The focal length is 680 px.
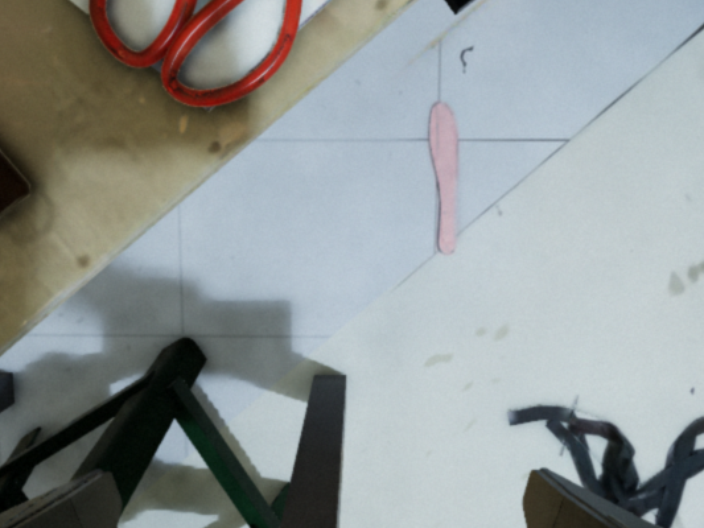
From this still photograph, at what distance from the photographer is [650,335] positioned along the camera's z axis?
1077 mm

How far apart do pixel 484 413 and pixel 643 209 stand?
40.8cm

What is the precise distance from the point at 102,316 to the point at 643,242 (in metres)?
0.863

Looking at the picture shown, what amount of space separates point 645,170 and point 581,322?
254 millimetres

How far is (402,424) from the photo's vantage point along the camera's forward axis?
1102 mm

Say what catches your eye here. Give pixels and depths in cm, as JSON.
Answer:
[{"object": "red handled scissors", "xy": [177, 25], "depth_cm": 38.2}, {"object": "green stool", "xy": [164, 403], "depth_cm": 92.4}, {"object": "dark strips", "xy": [671, 482], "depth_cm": 110.5}, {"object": "pink flat strip", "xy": [440, 119], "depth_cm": 103.0}]

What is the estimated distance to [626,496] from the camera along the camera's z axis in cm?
110.6

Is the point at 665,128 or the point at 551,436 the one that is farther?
the point at 551,436

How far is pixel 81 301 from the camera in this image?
3.540 feet

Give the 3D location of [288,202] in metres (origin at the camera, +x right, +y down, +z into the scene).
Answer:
(-0.099, -0.096, 1.054)

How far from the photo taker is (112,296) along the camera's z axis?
107.7 cm

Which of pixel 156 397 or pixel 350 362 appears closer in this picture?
pixel 156 397

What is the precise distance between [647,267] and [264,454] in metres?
0.682

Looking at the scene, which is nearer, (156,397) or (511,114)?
(156,397)

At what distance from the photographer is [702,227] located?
1052 mm

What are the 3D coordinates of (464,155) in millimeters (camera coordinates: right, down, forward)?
(172, -168, 1041)

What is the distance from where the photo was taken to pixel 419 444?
3.631ft

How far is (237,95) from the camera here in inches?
15.31
